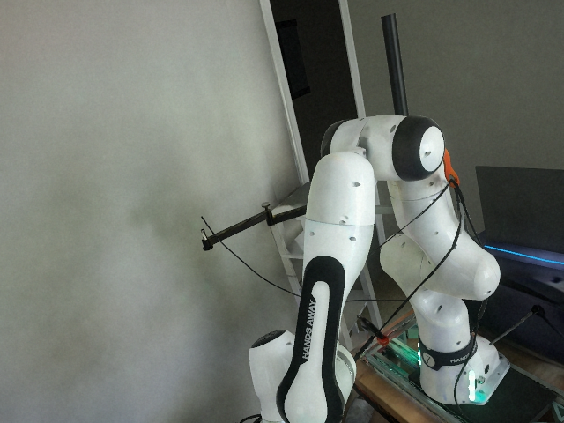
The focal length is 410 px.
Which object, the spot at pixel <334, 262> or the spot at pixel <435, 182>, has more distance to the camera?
the spot at pixel <435, 182>

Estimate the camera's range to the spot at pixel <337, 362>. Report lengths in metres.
0.647 meters

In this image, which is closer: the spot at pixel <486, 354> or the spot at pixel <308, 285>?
the spot at pixel <308, 285>

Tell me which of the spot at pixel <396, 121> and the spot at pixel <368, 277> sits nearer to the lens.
the spot at pixel <396, 121>

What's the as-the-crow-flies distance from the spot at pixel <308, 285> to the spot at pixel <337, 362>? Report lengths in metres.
0.149 meters

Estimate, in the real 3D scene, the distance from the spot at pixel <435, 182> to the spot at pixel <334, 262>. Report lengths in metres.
0.282 meters

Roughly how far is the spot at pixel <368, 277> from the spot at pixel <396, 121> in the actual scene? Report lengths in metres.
1.685 meters

